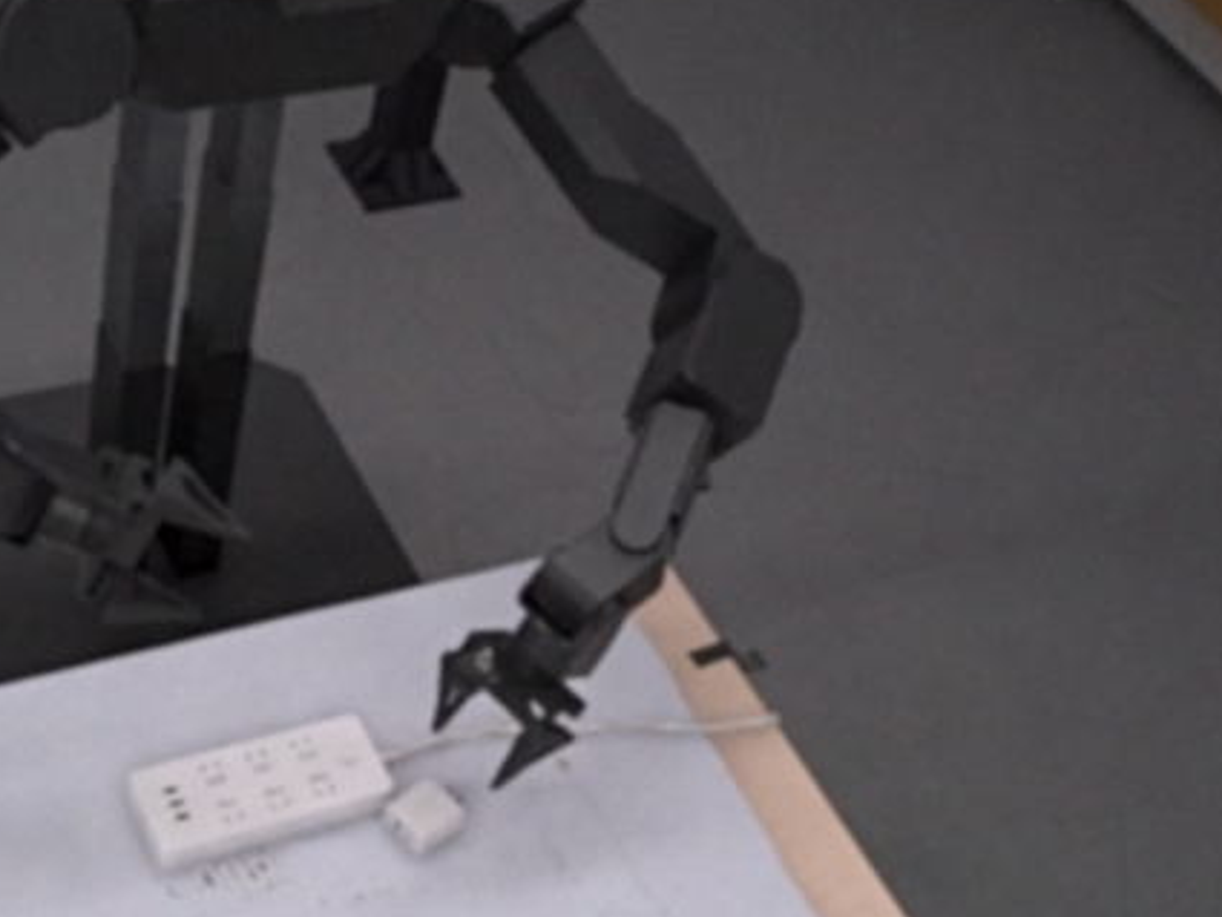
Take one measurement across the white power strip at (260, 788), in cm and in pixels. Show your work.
Actual size ≈ 23.3 cm
Edge pixels: (138, 823), (388, 753)
Apparent size = √((388 - 138)² + (823 - 753)²) = 260 px
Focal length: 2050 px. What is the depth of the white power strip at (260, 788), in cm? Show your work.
Distance = focal length · actual size / apparent size = 2050 · 23.3 / 260 = 183.7 cm
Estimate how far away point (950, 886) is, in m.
2.60
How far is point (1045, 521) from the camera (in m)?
3.04
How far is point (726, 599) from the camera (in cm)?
284.9
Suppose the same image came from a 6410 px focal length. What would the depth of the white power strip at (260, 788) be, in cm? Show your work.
Distance = focal length · actual size / apparent size = 6410 · 23.3 / 260 = 574.4 cm
